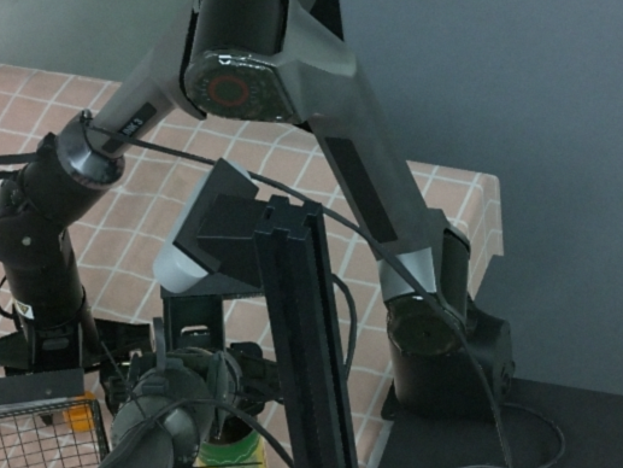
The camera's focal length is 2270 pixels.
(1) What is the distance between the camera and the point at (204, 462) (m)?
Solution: around 1.80 meters
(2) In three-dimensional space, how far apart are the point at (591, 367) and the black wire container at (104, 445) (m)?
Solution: around 1.21 meters
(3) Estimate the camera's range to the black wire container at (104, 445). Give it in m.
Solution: around 1.65 meters
